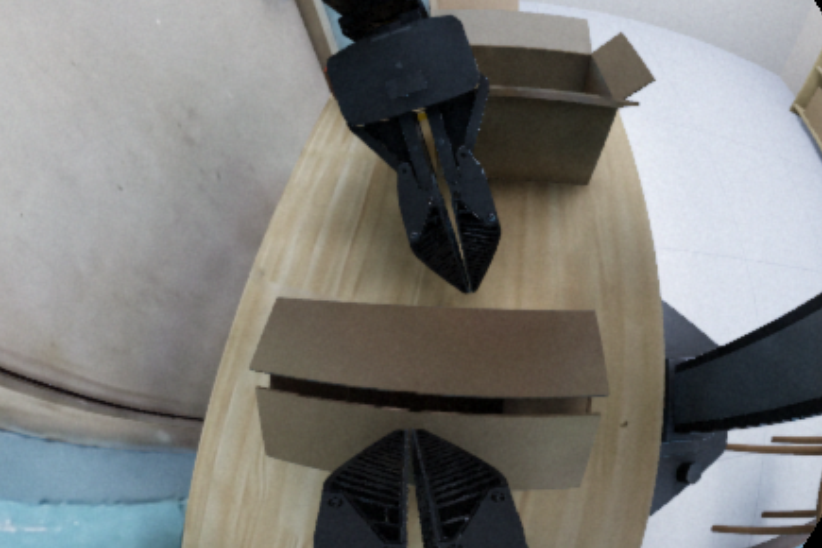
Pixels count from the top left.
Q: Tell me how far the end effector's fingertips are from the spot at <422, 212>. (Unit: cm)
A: 12.8
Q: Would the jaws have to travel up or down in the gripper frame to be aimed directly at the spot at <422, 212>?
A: up
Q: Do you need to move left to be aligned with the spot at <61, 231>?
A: Yes
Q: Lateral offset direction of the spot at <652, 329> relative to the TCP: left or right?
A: right
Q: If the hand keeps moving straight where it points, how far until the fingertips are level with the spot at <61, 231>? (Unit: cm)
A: 11.7
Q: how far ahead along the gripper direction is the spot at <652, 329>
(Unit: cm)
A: 12.1
